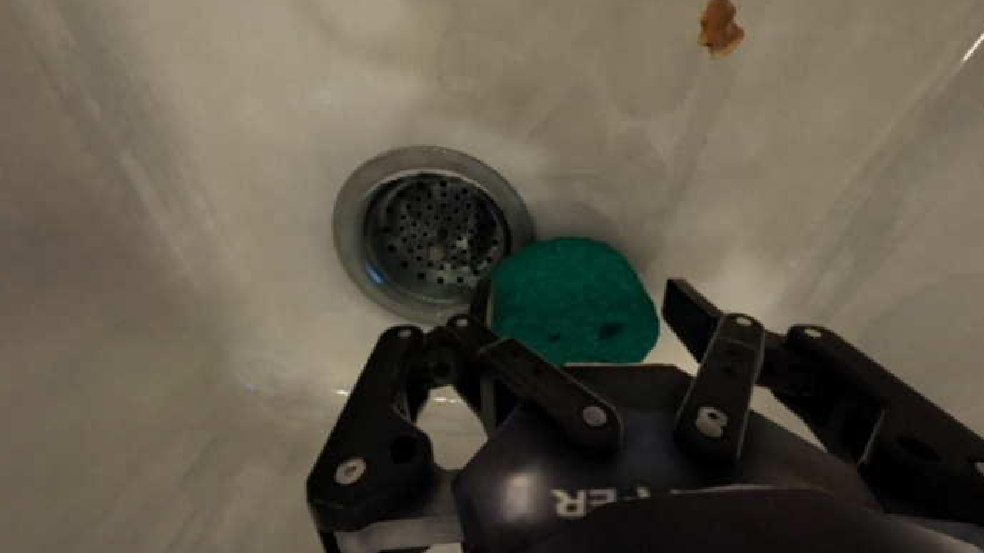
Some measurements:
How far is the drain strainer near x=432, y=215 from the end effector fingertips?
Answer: 91 millimeters
